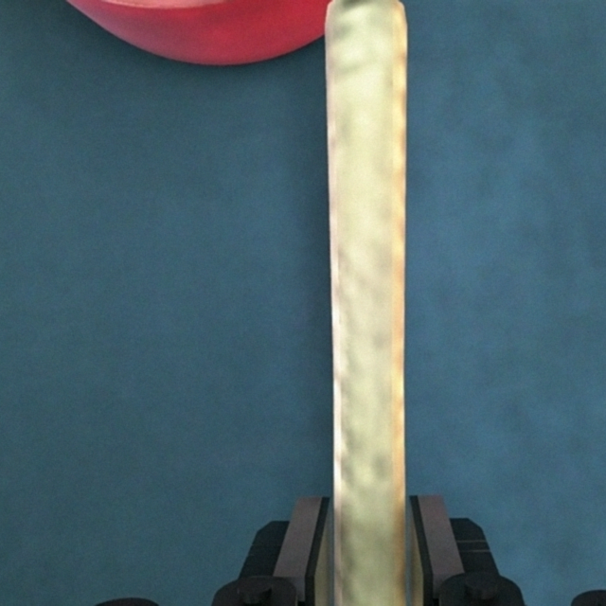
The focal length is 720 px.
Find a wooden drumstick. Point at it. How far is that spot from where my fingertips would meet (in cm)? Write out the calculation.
Where the fingertips would meet: pixel (370, 556), depth ≈ 14.4 cm
Wooden drumstick: pixel (371, 292), depth ≈ 13.2 cm
Ahead = object depth - fingertip depth = 13.2 - 14.4 = -1.2 cm
Right of the fingertips ≈ 0.1 cm
Down from the fingertips ≈ -5.2 cm
Total distance = √(ahead² + right² + down²) = √((-1.2)² + 0.1² + (-5.2)²) = 5.3 cm
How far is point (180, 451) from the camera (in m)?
0.195
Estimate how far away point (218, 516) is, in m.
0.197
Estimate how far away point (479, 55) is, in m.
0.187
